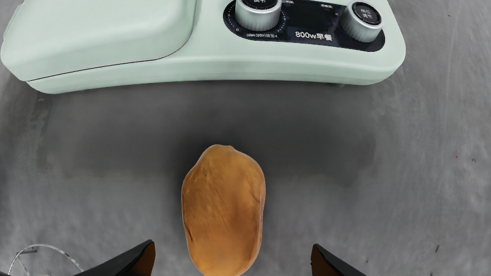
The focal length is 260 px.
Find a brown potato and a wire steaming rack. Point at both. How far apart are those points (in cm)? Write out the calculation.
Brown potato: pixel (215, 202), depth ≈ 15.8 cm
Wire steaming rack: pixel (53, 247), depth ≈ 15.7 cm
Difference in the image plane ≈ 13.4 cm
Depth difference = 15.8 − 15.7 = 0.1 cm
Total distance = √(difference in the image plane² + depth difference²) = √(13.4² + 0.1²) = 13.4 cm
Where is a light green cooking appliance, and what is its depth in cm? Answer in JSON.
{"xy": [113, 18], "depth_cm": 13.2}
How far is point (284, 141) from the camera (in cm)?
21.5
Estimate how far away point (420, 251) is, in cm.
20.0
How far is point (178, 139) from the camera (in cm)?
21.2
